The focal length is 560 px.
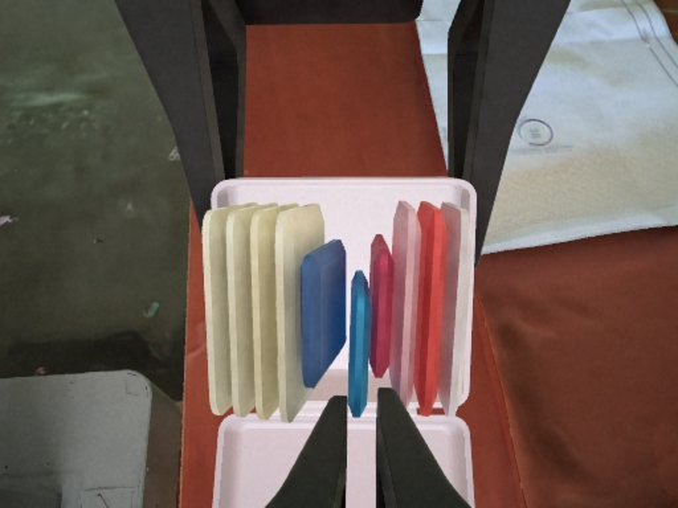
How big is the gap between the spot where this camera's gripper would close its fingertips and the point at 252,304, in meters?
0.031

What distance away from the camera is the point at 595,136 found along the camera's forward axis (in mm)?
398

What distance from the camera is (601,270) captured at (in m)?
0.347

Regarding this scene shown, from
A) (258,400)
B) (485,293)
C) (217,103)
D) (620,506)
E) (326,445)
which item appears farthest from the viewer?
(485,293)

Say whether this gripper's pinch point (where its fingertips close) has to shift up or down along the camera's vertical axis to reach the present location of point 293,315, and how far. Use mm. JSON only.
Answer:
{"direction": "up", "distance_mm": 20}

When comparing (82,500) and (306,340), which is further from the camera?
(82,500)

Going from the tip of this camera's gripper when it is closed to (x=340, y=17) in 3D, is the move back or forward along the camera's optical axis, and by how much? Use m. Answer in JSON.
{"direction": "forward", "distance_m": 0.053}

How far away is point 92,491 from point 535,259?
0.803 metres

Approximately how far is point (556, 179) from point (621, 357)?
0.125 meters

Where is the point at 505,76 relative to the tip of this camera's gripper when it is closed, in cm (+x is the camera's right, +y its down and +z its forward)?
(2.9, -6.8, 0.2)

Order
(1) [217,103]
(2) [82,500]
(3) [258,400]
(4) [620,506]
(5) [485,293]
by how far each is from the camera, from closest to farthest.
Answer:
1. (3) [258,400]
2. (1) [217,103]
3. (4) [620,506]
4. (5) [485,293]
5. (2) [82,500]

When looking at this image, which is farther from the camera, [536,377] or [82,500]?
[82,500]

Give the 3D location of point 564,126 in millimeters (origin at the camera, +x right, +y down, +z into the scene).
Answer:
(164, -93, 403)

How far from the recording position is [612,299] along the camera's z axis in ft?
1.115

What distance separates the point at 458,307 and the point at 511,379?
0.750 ft

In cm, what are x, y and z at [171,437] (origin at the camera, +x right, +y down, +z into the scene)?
(-30.8, 33.7, 102.1)

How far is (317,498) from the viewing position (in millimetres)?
73

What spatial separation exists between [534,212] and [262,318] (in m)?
0.291

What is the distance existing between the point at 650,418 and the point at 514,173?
6.77 inches

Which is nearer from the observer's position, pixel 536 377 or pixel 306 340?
pixel 306 340

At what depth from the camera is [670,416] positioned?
30.8cm

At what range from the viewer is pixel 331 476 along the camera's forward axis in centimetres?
7.8

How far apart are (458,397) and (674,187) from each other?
33.5cm

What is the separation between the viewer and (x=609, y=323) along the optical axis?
334 millimetres

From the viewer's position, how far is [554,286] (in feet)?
1.136

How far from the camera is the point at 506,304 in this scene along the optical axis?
34.0 cm

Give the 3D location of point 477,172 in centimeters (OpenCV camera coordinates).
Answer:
(3.0, -1.7, 11.9)
